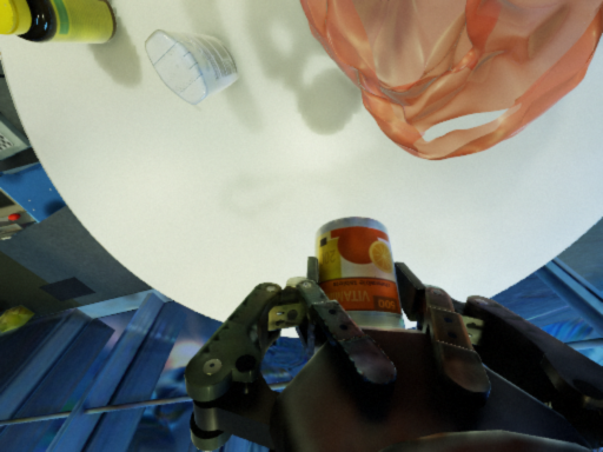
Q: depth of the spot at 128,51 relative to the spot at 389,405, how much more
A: ~19.3 centimeters
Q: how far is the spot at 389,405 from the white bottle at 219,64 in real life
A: ~26.4 centimeters
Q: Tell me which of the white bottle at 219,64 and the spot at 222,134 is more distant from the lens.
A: The spot at 222,134
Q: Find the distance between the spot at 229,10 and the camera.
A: ~23.5 centimeters
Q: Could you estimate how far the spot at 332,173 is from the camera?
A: ~34.6 centimeters
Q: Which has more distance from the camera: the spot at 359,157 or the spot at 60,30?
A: The spot at 359,157
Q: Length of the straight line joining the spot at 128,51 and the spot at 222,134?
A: ~12.4 centimeters
